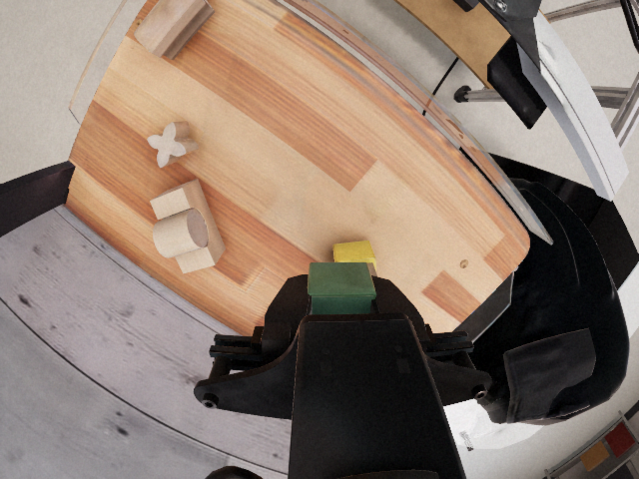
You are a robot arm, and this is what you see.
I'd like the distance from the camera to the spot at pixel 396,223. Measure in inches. Roughly 9.0 inches
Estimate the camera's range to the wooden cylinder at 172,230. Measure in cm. Roughly 18.4 centimeters
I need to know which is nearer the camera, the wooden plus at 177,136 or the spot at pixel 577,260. The wooden plus at 177,136
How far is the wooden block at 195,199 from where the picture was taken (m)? Roughly 0.200 meters
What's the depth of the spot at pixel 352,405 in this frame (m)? Roughly 0.049 meters
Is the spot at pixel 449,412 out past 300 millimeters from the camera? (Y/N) Y
